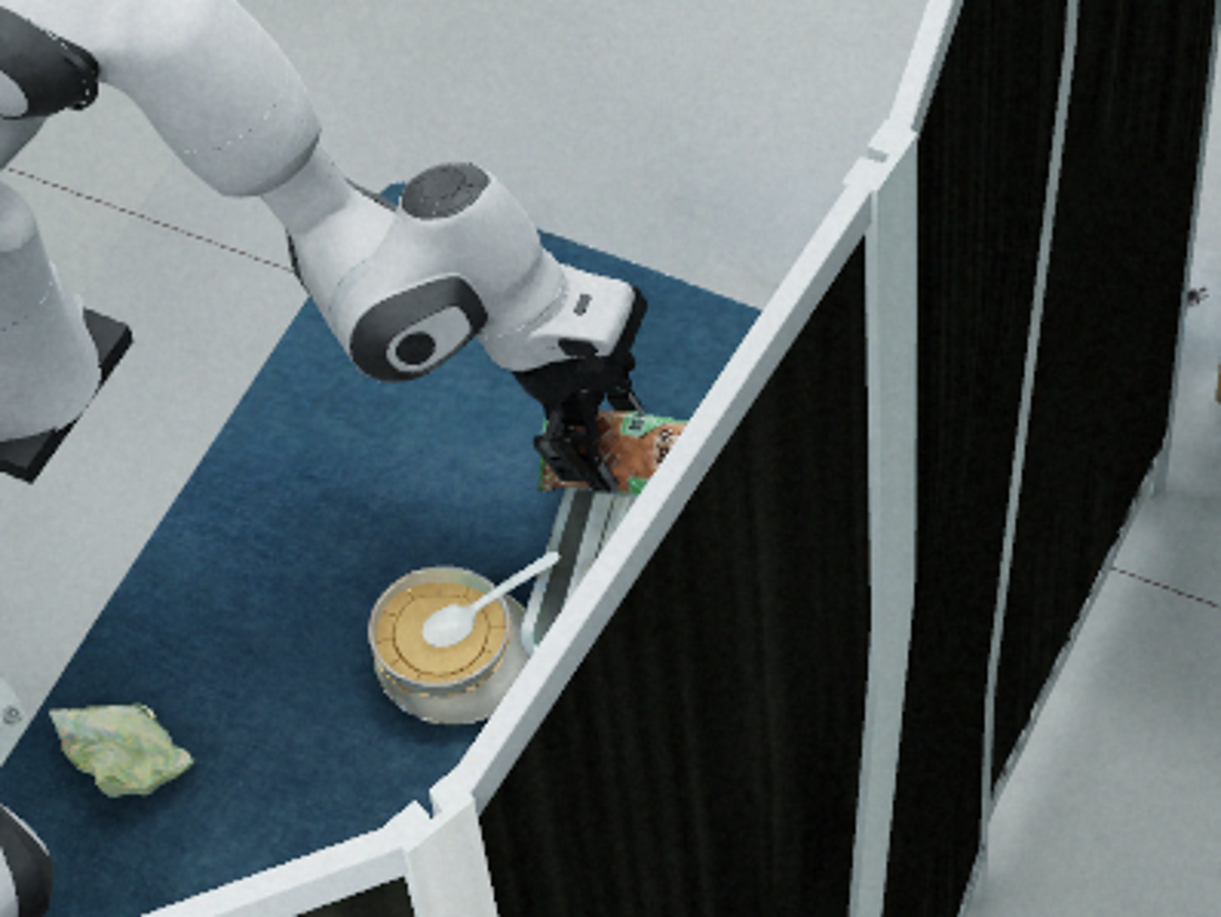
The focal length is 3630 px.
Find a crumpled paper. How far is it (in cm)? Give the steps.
Position in the image: (133, 768)
Opposite edges: (83, 771), (151, 711)
Size in the image = sqrt((151 - 83)^2 + (771 - 711)^2) = 91 px
Physical size ≈ 7.3 cm
Distance from the camera = focal length * physical size / size in the image = 3630 * 7.3 / 91 = 291.2 cm
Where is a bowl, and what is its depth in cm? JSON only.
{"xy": [483, 673], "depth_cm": 300.4}
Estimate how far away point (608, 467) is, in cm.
305.7
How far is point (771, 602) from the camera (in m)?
2.152
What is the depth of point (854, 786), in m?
2.553
